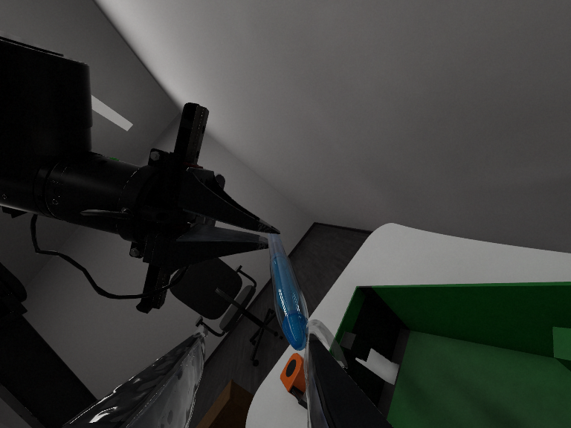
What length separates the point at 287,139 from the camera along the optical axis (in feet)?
4.490

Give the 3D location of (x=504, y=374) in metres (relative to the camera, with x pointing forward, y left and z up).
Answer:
(0.161, -0.162, -0.119)

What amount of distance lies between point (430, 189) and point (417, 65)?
1.620ft

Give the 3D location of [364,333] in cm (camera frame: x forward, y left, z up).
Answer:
(24.7, -9.0, -13.5)

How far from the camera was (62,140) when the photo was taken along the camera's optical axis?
0.146 m

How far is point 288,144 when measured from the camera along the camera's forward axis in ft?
4.685

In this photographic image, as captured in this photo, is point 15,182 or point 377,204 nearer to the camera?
point 15,182

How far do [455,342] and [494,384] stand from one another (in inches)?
1.58

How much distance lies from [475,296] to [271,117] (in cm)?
127.0

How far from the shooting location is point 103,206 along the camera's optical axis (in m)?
0.148

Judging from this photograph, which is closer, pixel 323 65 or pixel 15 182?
pixel 15 182

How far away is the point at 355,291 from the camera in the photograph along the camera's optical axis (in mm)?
265

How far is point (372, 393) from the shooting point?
0.736 feet

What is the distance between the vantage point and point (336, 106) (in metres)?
0.785

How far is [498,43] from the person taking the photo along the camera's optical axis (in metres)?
0.367

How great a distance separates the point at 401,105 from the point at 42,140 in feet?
2.311

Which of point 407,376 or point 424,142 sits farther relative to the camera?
point 424,142
